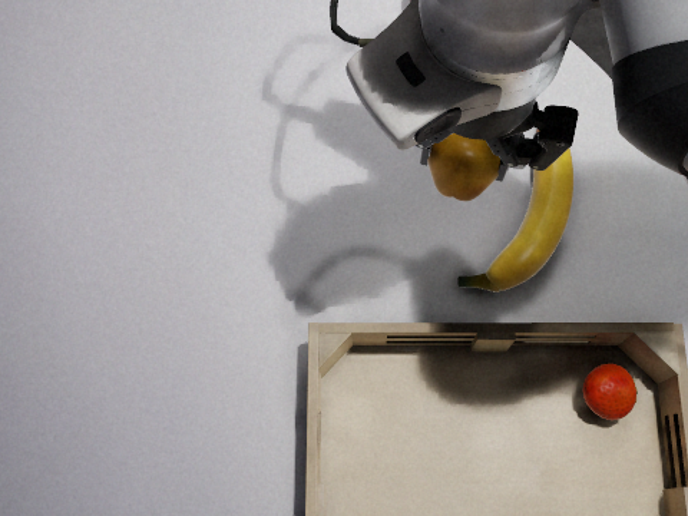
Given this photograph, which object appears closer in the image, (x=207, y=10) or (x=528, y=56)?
(x=528, y=56)

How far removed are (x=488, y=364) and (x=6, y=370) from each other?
1.387 feet

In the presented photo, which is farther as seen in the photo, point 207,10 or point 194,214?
point 207,10

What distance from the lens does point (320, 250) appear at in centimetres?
75.9

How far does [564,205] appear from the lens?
0.734m

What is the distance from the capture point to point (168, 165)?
789 millimetres

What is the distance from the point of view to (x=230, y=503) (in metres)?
0.693

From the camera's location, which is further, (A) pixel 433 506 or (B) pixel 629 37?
(A) pixel 433 506

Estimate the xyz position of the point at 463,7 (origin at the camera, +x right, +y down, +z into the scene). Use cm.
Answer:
(5.9, -12.3, 41.3)

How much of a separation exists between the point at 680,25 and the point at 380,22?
0.495m

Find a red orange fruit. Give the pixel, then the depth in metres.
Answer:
[612, 384], 0.668 metres

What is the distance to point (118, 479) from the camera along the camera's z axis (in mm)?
701

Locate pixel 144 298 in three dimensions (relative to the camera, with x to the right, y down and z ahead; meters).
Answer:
(-0.181, 0.037, 0.749)

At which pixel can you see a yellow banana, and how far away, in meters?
(531, 250), 0.718 meters

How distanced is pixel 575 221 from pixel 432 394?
0.207 meters

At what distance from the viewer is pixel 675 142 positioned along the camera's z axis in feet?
1.246

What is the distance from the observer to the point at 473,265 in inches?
29.58

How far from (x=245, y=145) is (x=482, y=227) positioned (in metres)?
0.235

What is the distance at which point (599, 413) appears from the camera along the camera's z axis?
677 mm
